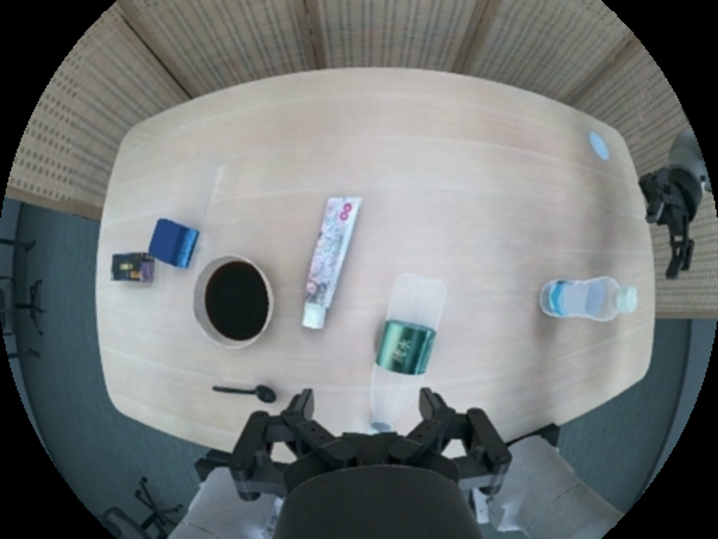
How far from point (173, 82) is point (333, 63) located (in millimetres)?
561

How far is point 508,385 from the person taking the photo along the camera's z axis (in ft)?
1.04

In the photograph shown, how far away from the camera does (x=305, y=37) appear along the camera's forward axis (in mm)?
501

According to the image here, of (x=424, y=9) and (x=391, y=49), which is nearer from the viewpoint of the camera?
(x=424, y=9)

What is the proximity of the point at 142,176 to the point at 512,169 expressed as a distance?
28.12 inches

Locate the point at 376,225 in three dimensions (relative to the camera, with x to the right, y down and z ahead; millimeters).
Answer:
(24, -61, 339)

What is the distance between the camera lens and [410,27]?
1.544 ft

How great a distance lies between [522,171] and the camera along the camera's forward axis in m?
0.34

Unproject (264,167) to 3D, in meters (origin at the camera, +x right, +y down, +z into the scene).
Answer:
(-0.148, -0.159, 0.349)

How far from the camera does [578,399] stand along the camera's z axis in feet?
1.01

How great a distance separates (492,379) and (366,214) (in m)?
0.31

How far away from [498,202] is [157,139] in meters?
0.68

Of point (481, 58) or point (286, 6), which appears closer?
point (286, 6)

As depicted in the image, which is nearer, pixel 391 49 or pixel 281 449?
pixel 281 449

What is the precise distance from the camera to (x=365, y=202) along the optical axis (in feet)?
1.12

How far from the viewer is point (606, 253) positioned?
0.33 m

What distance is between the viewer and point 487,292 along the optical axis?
12.93 inches
